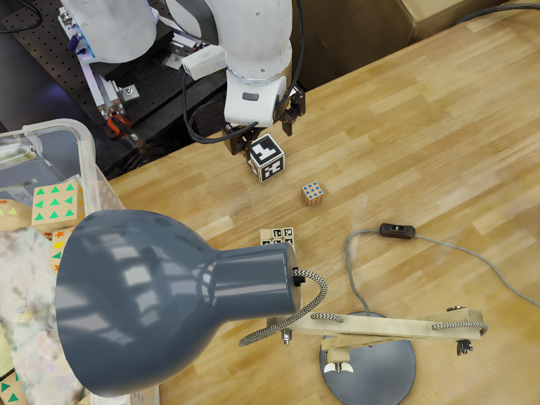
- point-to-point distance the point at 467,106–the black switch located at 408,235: 12.9 inches
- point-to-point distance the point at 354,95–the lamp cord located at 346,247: 13.4 inches
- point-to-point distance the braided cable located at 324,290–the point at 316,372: 15.7 inches
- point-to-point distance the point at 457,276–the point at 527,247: 5.4 inches
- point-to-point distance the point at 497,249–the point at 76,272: 27.5 inches
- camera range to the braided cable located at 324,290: 13.3 inches
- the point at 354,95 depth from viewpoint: 35.9 inches
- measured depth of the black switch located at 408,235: 29.8 inches
